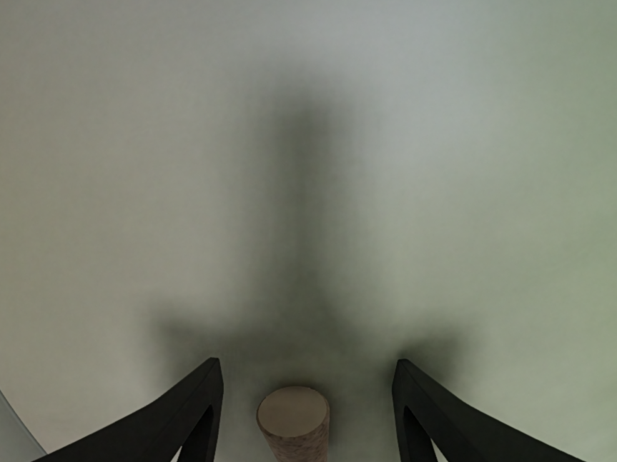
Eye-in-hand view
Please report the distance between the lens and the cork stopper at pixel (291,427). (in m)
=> about 0.095 meters
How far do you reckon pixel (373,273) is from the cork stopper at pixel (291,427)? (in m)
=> about 0.051 meters
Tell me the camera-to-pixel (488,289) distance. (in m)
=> about 0.094 meters
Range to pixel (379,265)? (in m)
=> about 0.096 meters
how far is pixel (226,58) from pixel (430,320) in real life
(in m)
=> about 0.092 meters
